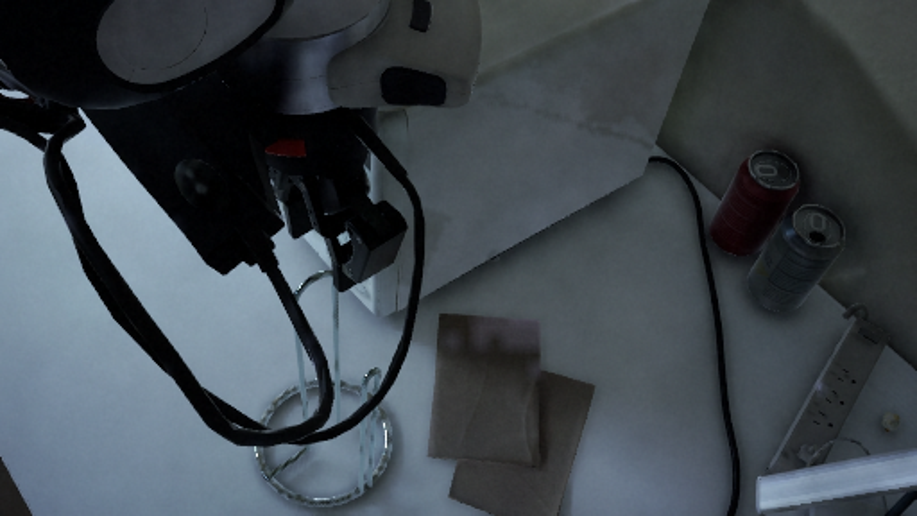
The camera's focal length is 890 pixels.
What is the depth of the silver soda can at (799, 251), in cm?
97.4
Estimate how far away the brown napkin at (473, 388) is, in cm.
90.7
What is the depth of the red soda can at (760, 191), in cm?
99.9
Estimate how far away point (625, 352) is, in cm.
94.2
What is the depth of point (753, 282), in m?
0.982
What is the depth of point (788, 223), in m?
0.912
